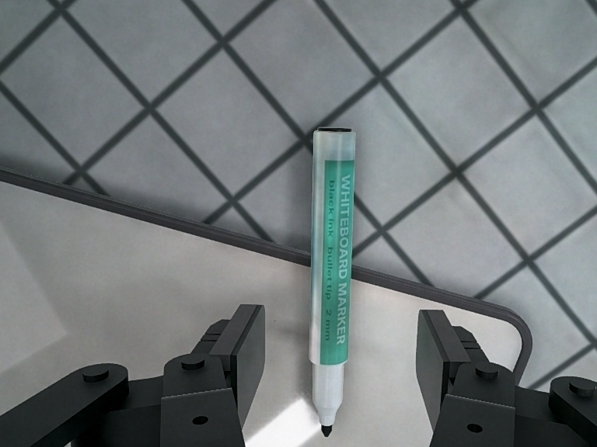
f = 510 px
Find the true width of the marker. [cm] Tell me briefly. Answer: 1.5 centimeters wide.
Work out how far the marker is from the camera's viewpoint. [cm] Answer in a sentence. Answer: Its depth is about 19.3 centimeters.
How much length does the marker have (cm)? Tell me briefly. Answer: around 12.2 centimeters
